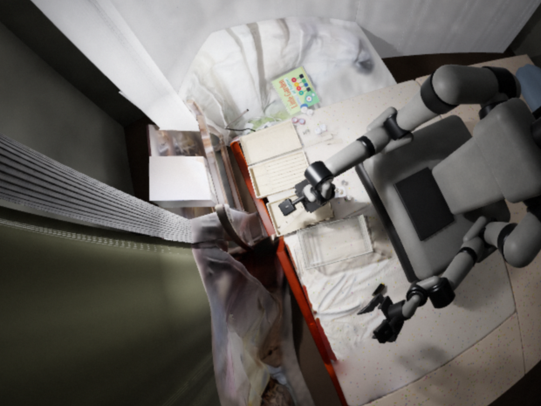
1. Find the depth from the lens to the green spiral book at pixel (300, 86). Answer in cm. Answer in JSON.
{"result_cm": 111.9}
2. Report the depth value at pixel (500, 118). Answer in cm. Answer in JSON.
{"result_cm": 36.3}
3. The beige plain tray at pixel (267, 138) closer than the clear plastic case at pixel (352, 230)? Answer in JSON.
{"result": false}
